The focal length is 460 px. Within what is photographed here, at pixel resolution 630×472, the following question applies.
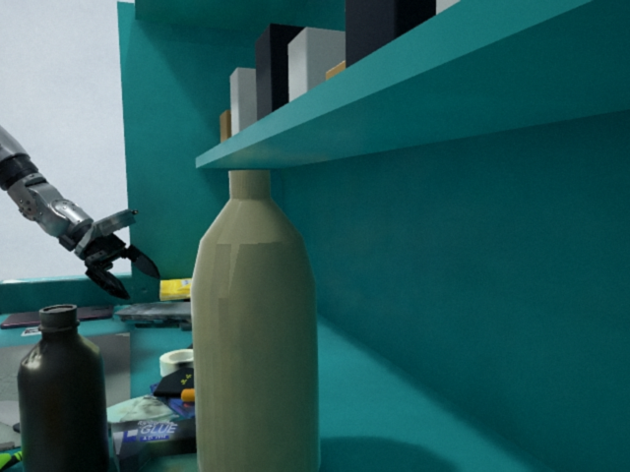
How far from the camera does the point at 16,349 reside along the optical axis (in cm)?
66.2

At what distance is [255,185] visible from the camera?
33.2 centimetres

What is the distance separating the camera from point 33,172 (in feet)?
2.551

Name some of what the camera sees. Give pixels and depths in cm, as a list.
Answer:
- smartphone (28, 321): 78.6 cm
- beige bottle (261, 348): 31.1 cm
- dark bottle (47, 417): 32.9 cm

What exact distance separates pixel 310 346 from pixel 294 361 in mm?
19

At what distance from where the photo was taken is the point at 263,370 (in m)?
0.312

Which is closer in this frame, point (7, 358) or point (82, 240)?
point (7, 358)

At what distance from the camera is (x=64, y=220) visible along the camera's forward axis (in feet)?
2.495

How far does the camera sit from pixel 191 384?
0.501 m

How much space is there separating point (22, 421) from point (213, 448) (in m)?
0.140

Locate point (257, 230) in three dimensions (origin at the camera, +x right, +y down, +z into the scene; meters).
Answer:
(-0.040, -0.004, 0.318)

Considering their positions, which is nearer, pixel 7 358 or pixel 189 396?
pixel 189 396

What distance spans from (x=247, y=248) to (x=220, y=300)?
0.127 ft

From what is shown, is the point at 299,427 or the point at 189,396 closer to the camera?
the point at 299,427

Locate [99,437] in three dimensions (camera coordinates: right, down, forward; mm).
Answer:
(-164, 153, 355)

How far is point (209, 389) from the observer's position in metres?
0.323

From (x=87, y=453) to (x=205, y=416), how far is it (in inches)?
3.86

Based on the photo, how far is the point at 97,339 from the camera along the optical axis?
70.1cm
